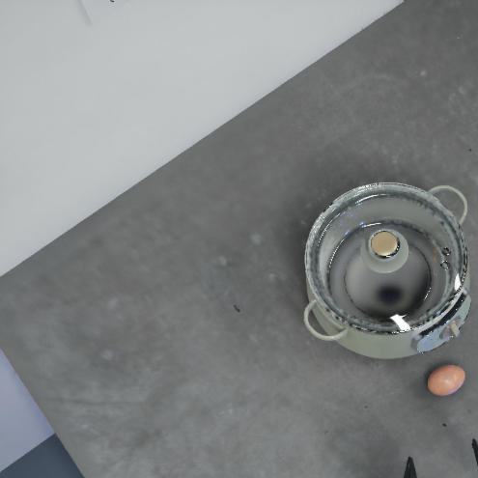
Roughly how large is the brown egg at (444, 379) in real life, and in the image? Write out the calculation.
True span ≈ 5.9 cm
Endpoints: (428, 388), (464, 370)
Span in pixels = sqrt((464 - 428)^2 + (388 - 370)^2) = 40 px
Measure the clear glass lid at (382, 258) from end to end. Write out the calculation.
True span ≈ 23.5 cm
Endpoints: (305, 258), (467, 258)
Span in pixels = 467 - 305 = 162 px
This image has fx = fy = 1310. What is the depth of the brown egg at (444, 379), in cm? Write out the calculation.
Depth = focal length * true span / span in pixels = 1310 * 5.9 / 40 = 193.2 cm
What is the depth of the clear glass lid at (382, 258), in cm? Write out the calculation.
Depth = focal length * true span / span in pixels = 1310 * 23.5 / 162 = 190.0 cm
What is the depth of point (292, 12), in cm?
200.8
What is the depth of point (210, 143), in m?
2.14
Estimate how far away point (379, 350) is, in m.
1.93
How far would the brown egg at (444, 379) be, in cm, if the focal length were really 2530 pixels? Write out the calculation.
Depth = focal length * true span / span in pixels = 2530 * 5.9 / 40 = 373.2 cm
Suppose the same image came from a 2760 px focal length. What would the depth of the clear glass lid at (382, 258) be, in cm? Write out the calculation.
Depth = focal length * true span / span in pixels = 2760 * 23.5 / 162 = 400.4 cm
